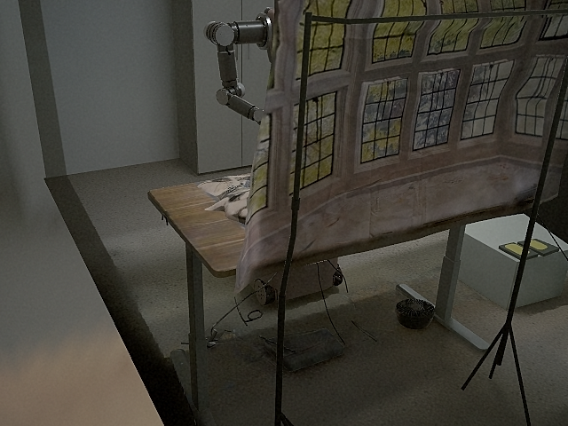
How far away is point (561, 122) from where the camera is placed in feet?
7.991

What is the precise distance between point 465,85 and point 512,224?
1.702m

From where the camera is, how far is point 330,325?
3078mm

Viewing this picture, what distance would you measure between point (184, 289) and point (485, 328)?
1665mm

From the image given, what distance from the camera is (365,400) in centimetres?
258.5

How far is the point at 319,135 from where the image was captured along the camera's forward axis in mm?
1823

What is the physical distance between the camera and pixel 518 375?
98.81 inches

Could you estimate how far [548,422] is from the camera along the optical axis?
2.501 metres

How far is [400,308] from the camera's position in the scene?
3.139m

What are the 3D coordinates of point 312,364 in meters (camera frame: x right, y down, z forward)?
(0.137, 0.719, 2.777)

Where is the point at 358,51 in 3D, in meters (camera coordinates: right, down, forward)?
(0.222, -0.484, 1.749)

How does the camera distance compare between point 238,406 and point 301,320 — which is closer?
point 238,406

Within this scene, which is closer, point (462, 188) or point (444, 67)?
point (444, 67)

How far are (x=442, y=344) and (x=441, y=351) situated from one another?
0.052m

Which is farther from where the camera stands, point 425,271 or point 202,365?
point 425,271

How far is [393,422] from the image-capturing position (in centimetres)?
247.6

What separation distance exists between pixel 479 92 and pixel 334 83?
2.181ft
